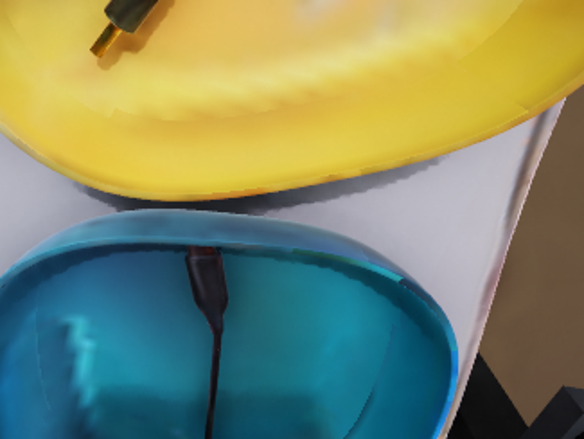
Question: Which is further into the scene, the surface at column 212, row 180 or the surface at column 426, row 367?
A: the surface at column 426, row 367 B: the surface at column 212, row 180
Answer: A

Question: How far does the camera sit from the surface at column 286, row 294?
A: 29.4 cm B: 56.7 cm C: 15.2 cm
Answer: C

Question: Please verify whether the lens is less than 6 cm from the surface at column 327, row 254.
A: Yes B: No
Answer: B

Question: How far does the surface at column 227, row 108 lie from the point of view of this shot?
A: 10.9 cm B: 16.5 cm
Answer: A

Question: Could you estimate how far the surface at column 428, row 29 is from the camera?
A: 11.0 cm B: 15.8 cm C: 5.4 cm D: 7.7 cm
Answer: A

